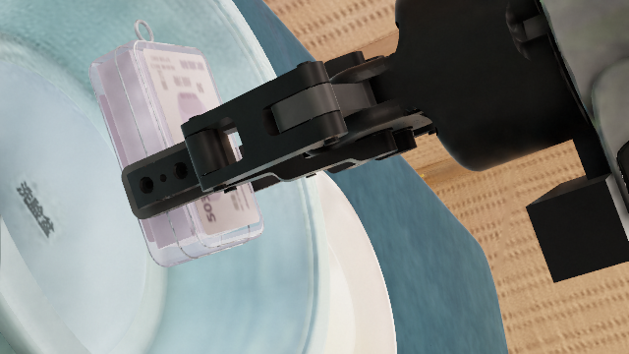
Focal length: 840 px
<question>Compared with the spot at column 32, row 56, is the spot at column 349, row 99 closer to the camera?
[A] Yes
[B] No</question>
<answer>[A]</answer>
<question>Give me the depth of the spot at column 103, row 144.
[A] 45.6 centimeters
[B] 71.3 centimeters</question>
<answer>[A]</answer>
<question>Give me the depth of the spot at column 396, row 36.
[A] 242.7 centimeters
[B] 117.9 centimeters</question>
<answer>[B]</answer>
<question>How far from the camera would you say the spot at column 548, row 10 is?
[A] 25.5 centimeters
[B] 47.3 centimeters
[C] 13.7 centimeters</question>
<answer>[A]</answer>
<question>How far is the spot at column 304, row 55 from where the picture was taken?
[A] 109.2 centimeters
[B] 77.9 centimeters</question>
<answer>[B]</answer>
<question>What is the depth value of the spot at column 573, row 36?
[A] 138.4 centimeters
[B] 25.3 centimeters
[C] 44.6 centimeters
[D] 78.6 centimeters</question>
<answer>[B]</answer>
